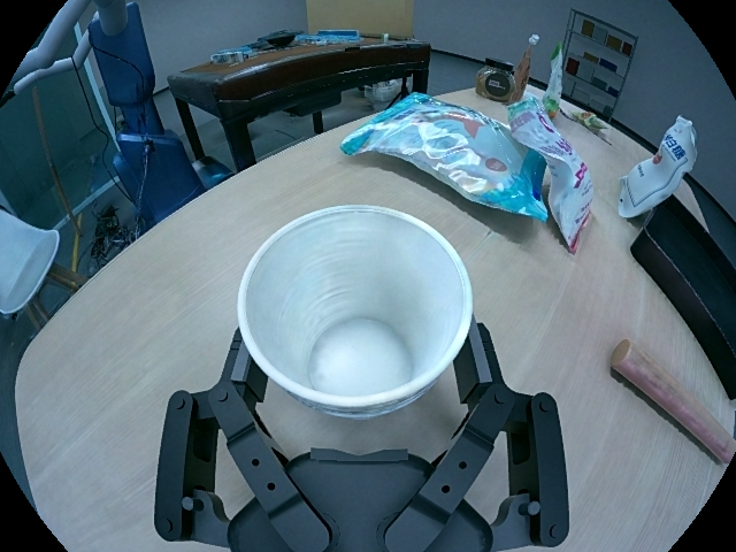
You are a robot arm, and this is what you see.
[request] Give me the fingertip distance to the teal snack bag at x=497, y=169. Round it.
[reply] 20 cm
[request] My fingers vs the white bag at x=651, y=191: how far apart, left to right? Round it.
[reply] 37 cm right
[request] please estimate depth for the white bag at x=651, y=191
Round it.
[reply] 22 cm
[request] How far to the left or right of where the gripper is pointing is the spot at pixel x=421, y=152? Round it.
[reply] 6 cm right
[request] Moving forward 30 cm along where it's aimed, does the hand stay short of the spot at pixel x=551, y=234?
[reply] no
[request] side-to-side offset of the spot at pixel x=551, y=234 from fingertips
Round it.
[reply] 19 cm right
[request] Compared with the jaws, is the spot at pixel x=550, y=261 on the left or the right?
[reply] right
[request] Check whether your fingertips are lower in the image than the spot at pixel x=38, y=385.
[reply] no
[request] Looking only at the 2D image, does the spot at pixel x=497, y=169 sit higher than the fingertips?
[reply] yes
